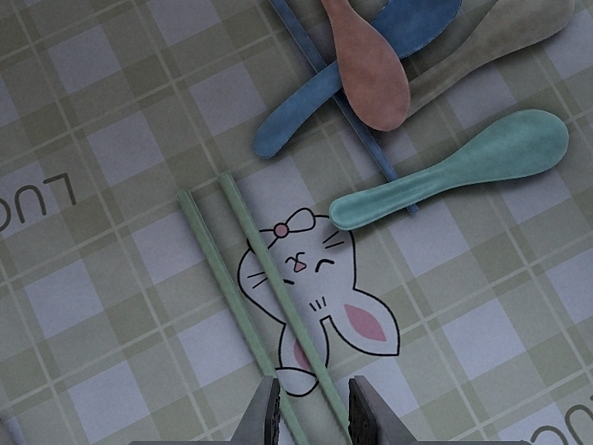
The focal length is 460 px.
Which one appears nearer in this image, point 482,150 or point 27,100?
point 482,150

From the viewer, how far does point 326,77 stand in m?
0.249

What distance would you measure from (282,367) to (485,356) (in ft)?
0.361

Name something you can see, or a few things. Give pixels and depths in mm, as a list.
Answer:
- green chopstick (240,205): 252 mm
- pink spoon (381,75): 237 mm
- cream spoon (484,42): 257 mm
- teal spoon (536,133): 242 mm

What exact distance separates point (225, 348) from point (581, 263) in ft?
0.661

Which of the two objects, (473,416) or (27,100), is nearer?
(473,416)

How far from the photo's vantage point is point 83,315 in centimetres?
25.3

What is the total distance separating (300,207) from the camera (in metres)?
0.259

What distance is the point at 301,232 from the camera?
257mm

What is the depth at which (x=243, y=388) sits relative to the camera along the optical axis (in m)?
0.247

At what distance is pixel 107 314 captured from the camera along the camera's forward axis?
25.3cm

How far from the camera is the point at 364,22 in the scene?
0.253 meters

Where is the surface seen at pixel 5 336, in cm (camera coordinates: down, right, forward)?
(6.3, -16.0, 25.2)

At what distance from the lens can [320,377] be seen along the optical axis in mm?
241

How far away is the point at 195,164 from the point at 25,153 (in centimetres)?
9.9

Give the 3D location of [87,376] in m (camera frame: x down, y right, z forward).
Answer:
(0.084, -0.113, 0.249)

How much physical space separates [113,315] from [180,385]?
53mm
